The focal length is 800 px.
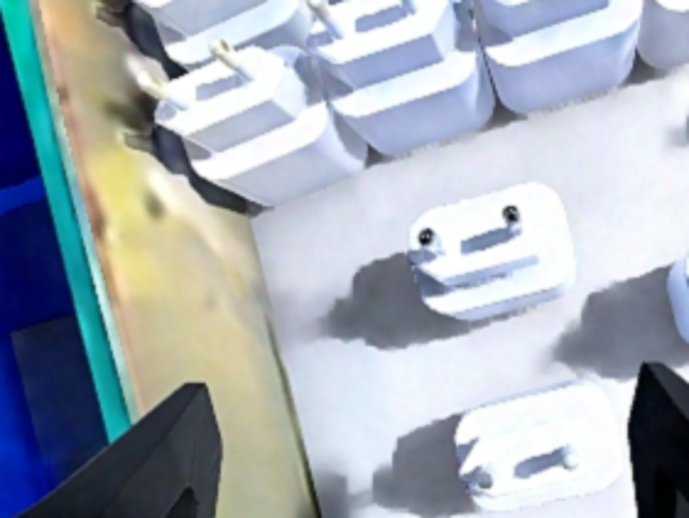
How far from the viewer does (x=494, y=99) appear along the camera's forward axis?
0.245 metres

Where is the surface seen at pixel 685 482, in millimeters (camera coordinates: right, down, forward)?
(40, 26, 87)

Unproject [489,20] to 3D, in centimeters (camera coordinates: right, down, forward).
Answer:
(3.7, -5.8, 20.6)

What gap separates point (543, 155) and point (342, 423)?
10.2 cm

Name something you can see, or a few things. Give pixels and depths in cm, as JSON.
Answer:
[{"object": "white charger plug", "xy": [498, 246], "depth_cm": 18.2}, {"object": "packed charger", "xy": [381, 65], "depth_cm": 20.4}]

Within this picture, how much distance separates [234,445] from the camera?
0.708ft

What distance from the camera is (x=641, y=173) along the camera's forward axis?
0.232 m

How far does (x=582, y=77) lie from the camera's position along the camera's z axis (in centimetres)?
22.3

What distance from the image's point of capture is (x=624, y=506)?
0.222 metres

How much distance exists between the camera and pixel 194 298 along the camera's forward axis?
0.223 metres

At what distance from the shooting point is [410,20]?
0.637ft

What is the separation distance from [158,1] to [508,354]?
132 mm

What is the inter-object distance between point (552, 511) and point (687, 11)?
140 mm

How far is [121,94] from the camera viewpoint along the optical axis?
0.226 m
